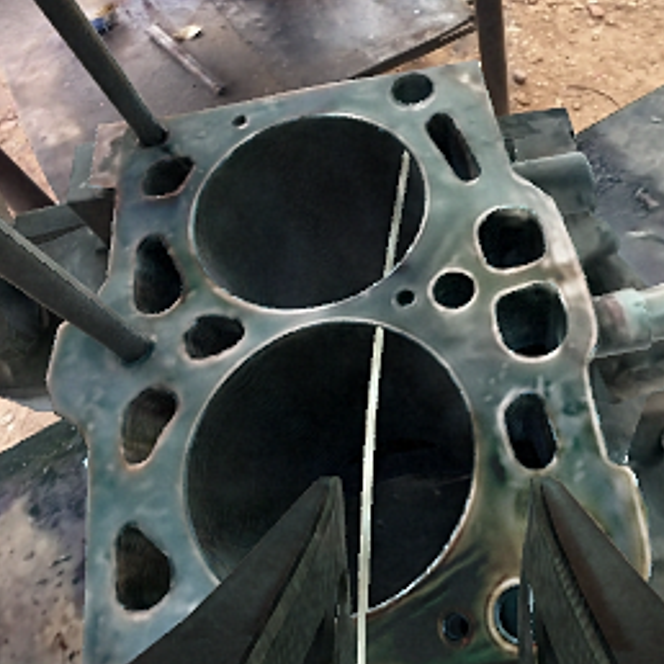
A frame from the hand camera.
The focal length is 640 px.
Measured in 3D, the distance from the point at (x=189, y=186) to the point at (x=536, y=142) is 13 centimetres.
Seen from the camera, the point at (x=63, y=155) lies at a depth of 132 centimetres.
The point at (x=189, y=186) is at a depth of 22 centimetres.
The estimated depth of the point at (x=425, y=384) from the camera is 22 centimetres.
